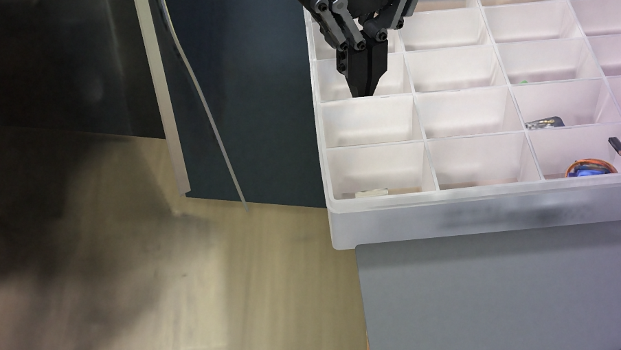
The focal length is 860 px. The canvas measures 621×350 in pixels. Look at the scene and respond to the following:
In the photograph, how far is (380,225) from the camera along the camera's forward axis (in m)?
0.533

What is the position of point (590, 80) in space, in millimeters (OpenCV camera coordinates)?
(189, -64, 580)

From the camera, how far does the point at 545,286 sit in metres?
0.516

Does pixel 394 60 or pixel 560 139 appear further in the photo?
pixel 394 60

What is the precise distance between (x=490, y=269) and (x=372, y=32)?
6.66 inches

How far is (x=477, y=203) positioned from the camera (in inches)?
20.66

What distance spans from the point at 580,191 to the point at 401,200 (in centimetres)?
11.0

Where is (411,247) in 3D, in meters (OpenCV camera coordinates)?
(0.063, 0.045, 0.542)

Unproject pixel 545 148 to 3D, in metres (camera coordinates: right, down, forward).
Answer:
(0.153, -0.017, 0.560)

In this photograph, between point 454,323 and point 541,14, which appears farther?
point 541,14

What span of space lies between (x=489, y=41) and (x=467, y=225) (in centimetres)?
15.5

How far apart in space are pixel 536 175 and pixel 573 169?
0.057 metres

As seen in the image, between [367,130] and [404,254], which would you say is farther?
[367,130]

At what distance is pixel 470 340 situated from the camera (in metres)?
0.493

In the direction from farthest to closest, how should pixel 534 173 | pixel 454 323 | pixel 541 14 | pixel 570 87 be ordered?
pixel 541 14 > pixel 570 87 > pixel 534 173 > pixel 454 323

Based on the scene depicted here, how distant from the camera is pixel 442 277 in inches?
20.66

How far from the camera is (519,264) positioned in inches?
20.79

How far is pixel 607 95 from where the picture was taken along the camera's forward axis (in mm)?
575

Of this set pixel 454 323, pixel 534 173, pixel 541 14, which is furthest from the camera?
pixel 541 14

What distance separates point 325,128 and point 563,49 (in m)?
0.182

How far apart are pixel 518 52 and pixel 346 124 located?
5.40 inches

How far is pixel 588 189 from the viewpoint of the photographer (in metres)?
0.521

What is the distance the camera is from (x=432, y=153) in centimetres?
55.6
